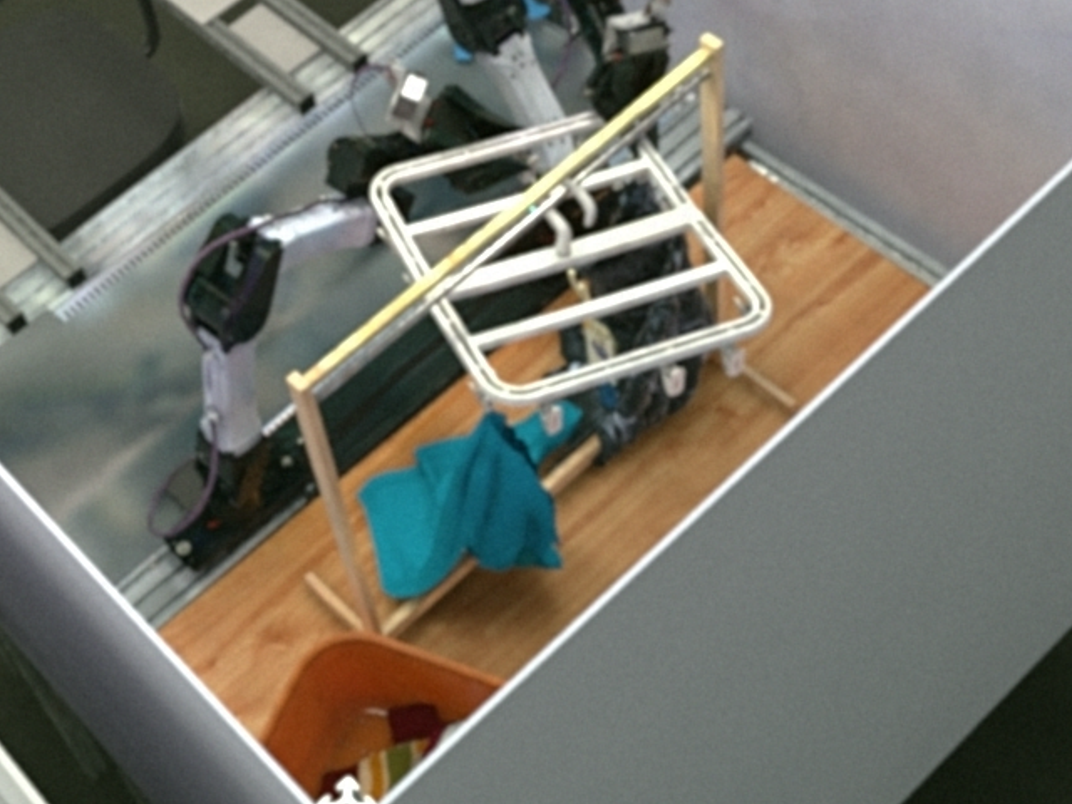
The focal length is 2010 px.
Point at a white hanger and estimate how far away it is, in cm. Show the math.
Position in the image: (501, 273)
Endpoints: (482, 408), (713, 229)
Span in pixels = sqrt((713 - 482)**2 + (408 - 229)**2) = 292 px
True span ~ 33.0 cm
Depth = focal length * true span / span in pixels = 2010 * 33.0 / 292 = 227.2 cm
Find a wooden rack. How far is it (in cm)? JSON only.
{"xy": [349, 349], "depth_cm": 201.9}
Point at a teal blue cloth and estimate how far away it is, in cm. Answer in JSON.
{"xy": [458, 491], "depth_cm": 224.2}
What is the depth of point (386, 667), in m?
2.323
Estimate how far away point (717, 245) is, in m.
2.206
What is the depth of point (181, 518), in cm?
263.0
